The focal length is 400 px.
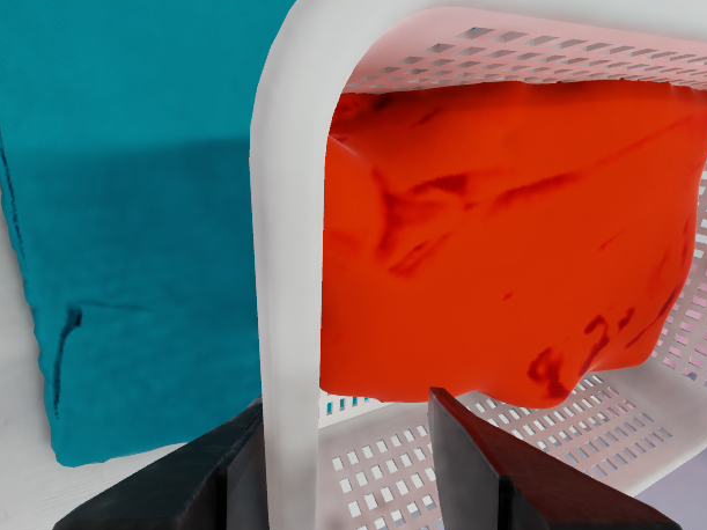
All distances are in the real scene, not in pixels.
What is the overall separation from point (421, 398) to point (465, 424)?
0.442 feet

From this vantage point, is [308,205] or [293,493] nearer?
[308,205]

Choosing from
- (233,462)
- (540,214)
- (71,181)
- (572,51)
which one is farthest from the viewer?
(71,181)

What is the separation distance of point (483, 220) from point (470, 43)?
8.3 cm

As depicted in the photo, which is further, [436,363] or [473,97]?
[436,363]

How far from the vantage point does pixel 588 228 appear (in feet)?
0.65

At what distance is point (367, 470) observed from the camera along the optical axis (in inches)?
9.42

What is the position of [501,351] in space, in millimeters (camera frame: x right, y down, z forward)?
(83, 48, 225)

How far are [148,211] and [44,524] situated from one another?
24.0 cm

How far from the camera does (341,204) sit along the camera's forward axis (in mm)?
130

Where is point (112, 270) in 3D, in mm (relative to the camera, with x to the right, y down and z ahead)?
(-140, 3, 232)

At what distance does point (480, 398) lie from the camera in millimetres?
296

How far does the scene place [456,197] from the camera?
0.16m

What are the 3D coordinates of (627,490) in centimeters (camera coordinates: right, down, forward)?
(17.2, 14.2, 25.2)

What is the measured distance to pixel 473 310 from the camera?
19.7cm

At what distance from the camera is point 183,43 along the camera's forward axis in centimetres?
20.7

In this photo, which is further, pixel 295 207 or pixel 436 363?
pixel 436 363

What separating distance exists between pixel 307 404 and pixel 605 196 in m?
0.17

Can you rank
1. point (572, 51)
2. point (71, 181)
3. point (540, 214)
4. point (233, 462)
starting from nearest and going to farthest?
point (233, 462) → point (572, 51) → point (540, 214) → point (71, 181)

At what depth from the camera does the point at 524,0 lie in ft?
0.25

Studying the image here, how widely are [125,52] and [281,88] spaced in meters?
0.18

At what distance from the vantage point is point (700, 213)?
28.1 centimetres

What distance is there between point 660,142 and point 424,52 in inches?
5.64
